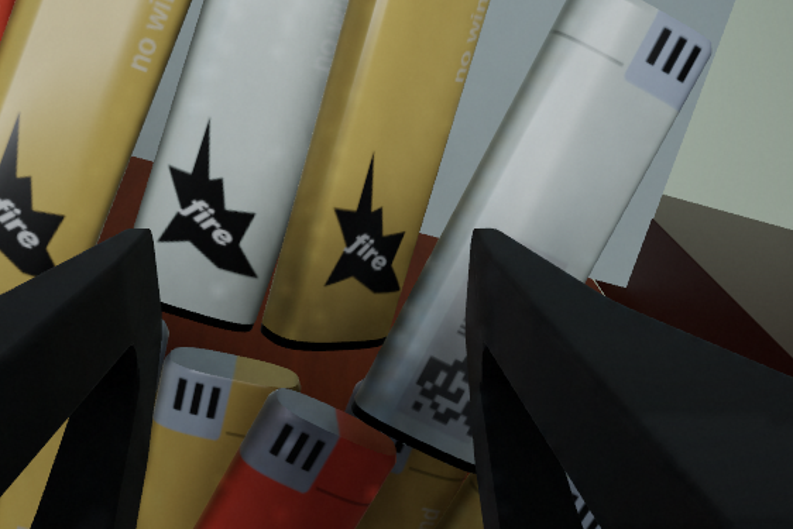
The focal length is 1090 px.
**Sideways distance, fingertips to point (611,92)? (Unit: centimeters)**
Around 4.6 centimeters to the right.

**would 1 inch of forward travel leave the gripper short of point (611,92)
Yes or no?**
Yes.

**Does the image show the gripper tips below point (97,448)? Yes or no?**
No.

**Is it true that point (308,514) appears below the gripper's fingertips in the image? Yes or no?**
Yes.

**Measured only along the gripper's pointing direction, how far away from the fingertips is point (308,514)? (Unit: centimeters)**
Point (308,514) is 2.7 centimeters ahead.

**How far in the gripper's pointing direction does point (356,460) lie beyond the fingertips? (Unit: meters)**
About 0.030 meters along the axis.

